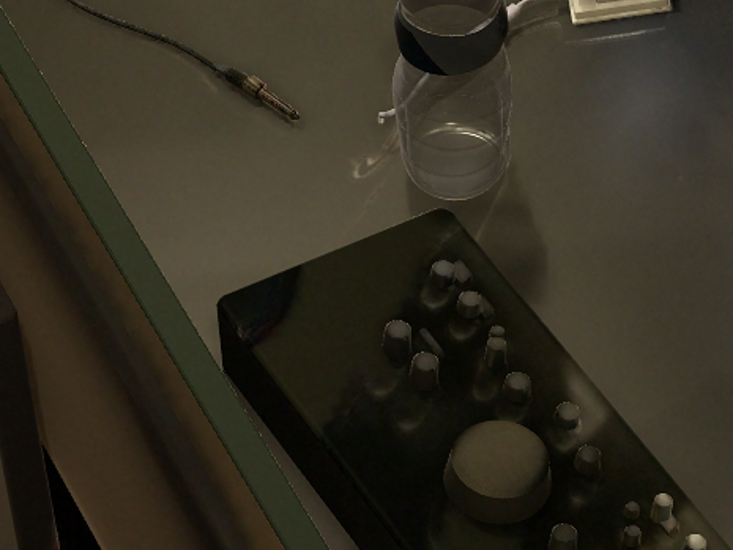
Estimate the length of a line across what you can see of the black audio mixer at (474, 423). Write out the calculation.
True span ≈ 15.6 cm
Opposite edges: (345, 531), (565, 348)
Apparent span = √((565 - 345)² + (531 - 348)²) = 286 px
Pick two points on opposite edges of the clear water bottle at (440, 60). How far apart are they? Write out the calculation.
True span ≈ 6.1 cm
Opposite edges: (397, 62), (507, 57)
Apparent span = √((507 - 397)² + (62 - 57)²) = 110 px
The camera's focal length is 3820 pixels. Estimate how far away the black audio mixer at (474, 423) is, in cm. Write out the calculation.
Distance from the camera = focal length × true span / apparent span = 3820 × 15.6 / 286 = 208.4 cm
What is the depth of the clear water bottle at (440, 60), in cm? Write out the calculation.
Distance from the camera = focal length × true span / apparent span = 3820 × 6.1 / 110 = 211.8 cm
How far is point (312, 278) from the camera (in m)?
2.089
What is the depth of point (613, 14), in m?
2.260
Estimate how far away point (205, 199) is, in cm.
219.8
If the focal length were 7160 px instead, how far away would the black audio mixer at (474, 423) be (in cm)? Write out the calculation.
Distance from the camera = focal length × true span / apparent span = 7160 × 15.6 / 286 = 390.5 cm
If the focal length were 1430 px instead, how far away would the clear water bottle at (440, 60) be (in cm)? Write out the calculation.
Distance from the camera = focal length × true span / apparent span = 1430 × 6.1 / 110 = 79.3 cm
